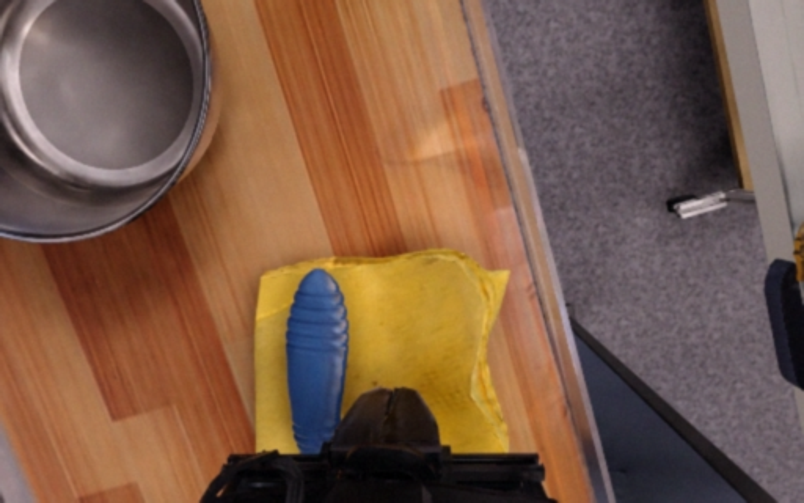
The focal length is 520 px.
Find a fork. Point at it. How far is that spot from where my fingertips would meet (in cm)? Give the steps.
Where the fingertips would meet: at (392, 412), depth ~ 20.9 cm
Fork: at (324, 299), depth ~ 20.2 cm
Forward = object depth - fingertip depth = 20.2 - 20.9 = -0.7 cm
Right of the fingertips ~ -2.7 cm
Down from the fingertips ~ -4.6 cm
Total distance = sqrt(forward**2 + right**2 + down**2) = sqrt((-0.7)**2 + (-2.7)**2 + (-4.6)**2) = 5.4 cm
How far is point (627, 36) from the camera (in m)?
0.778
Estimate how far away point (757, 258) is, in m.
0.831
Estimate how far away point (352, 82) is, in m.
0.212
